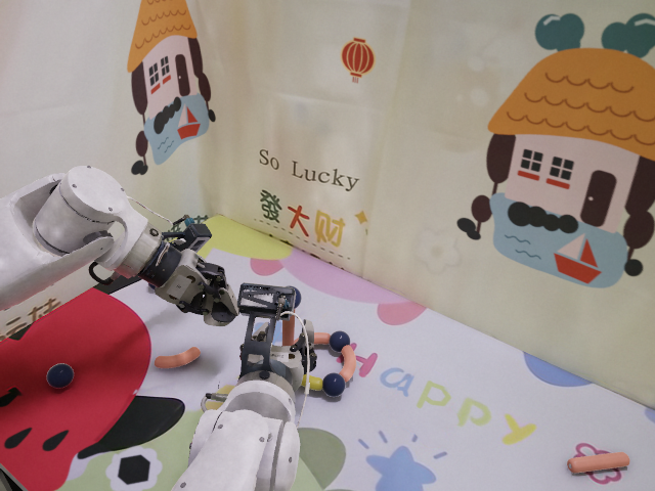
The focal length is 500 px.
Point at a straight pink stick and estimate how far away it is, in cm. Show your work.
Pixel: (581, 464)
Opposite edges: (568, 466), (629, 458)
Size in the image = √((629 - 568)² + (466 - 458)²) = 62 px
Actual size ≈ 8.7 cm
Depth = focal length · actual size / size in the image = 500 · 8.7 / 62 = 70.2 cm
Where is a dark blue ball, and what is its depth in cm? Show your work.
Pixel: (62, 380)
Opposite edges: (60, 363), (60, 388)
Size in the image = 388 - 363 = 25 px
Actual size ≈ 3.5 cm
Depth = focal length · actual size / size in the image = 500 · 3.5 / 25 = 70.0 cm
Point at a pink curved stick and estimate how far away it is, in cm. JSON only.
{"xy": [182, 358], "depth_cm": 78.0}
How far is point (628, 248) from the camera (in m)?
0.712
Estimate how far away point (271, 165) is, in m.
0.985
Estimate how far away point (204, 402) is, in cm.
59.3
